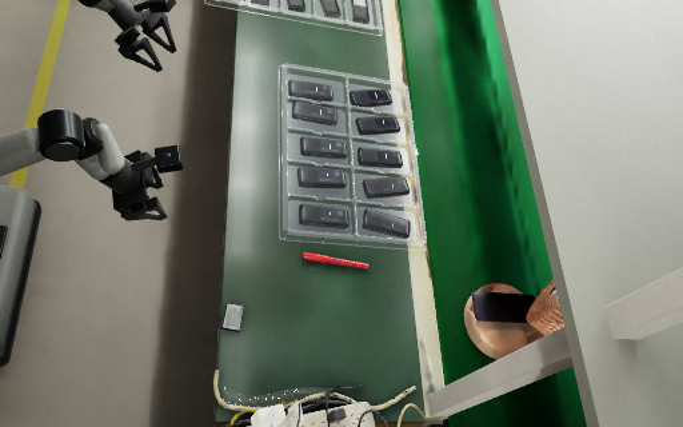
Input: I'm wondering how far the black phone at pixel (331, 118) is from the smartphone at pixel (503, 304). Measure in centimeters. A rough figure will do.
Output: I get 57 cm.
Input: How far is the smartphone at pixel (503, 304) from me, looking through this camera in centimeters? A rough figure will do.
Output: Maybe 124 cm.
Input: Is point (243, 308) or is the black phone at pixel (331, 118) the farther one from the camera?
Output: The black phone at pixel (331, 118) is more distant.
